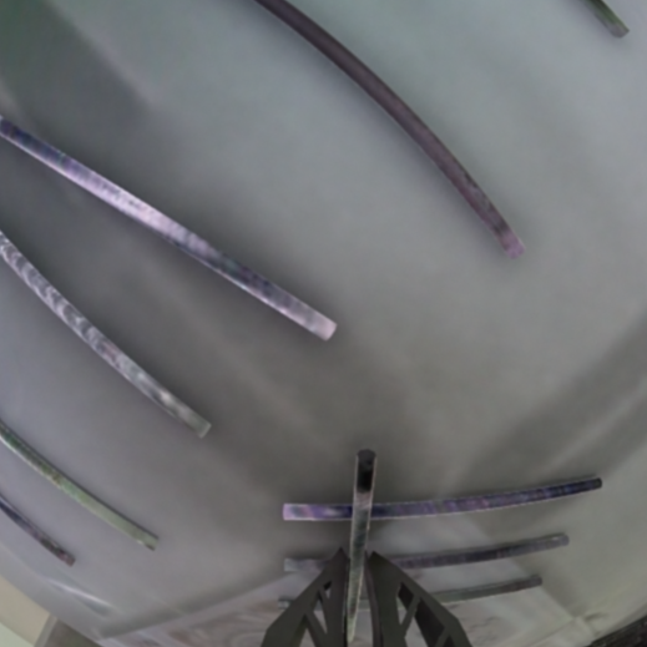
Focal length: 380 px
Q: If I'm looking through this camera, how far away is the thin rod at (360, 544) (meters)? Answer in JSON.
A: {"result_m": 0.097}
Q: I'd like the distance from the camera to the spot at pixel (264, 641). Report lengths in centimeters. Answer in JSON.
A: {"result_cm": 7.2}
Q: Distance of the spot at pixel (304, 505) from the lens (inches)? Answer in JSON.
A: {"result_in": 4.1}
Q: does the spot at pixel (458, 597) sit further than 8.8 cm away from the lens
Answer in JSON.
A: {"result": true}
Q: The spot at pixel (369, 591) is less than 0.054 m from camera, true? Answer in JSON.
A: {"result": false}
